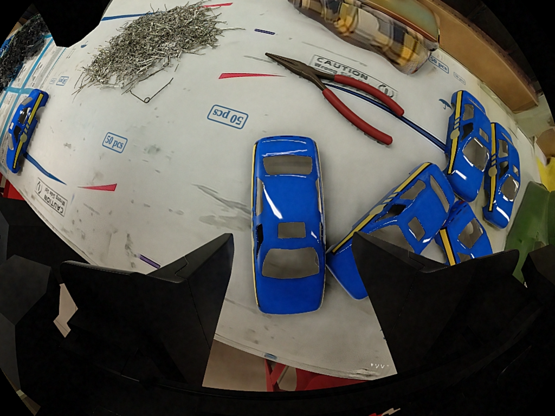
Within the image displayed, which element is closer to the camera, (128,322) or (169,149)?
(128,322)

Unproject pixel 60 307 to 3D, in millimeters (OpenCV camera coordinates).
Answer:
(-1365, 630, 802)

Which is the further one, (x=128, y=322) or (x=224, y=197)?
(x=224, y=197)

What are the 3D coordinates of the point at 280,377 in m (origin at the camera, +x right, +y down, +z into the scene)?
(0.014, 0.804, 0.829)

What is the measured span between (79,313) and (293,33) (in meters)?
0.267

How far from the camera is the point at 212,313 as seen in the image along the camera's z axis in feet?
0.249

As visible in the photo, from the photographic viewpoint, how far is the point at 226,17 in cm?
18.2

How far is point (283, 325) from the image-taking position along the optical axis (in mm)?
160

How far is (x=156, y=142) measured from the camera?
0.170m

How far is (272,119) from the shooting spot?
0.173m

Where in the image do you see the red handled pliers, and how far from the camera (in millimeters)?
(335, 102), 167 millimeters

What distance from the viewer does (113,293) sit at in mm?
37

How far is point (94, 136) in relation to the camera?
16.8cm

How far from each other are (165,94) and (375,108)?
0.198 metres

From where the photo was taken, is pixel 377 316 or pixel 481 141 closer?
pixel 377 316

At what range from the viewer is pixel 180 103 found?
17.2 centimetres

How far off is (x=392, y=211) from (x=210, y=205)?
149mm

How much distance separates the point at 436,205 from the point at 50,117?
0.454 meters
